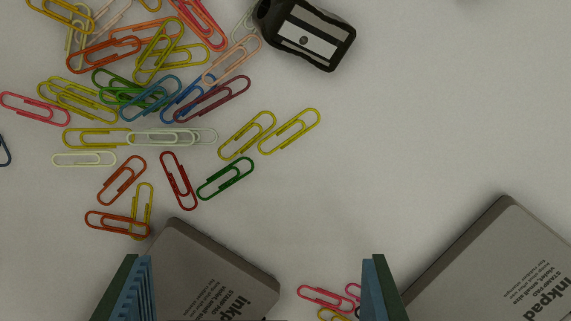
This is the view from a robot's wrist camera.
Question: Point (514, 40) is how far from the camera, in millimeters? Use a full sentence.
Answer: The camera sees point (514, 40) at a depth of 226 mm.

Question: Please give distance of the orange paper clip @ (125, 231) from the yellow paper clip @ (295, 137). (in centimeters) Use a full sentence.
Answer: The orange paper clip @ (125, 231) and the yellow paper clip @ (295, 137) are 8.4 cm apart.

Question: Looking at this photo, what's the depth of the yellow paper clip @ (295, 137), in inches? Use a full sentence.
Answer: From where the picture was taken, the yellow paper clip @ (295, 137) is about 9.4 in away.

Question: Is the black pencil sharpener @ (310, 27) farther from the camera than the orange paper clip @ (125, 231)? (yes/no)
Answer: no

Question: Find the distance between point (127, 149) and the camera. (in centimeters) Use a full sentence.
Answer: Measured from the camera, point (127, 149) is 24.4 cm away.

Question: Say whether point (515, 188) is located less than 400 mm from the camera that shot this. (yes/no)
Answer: yes

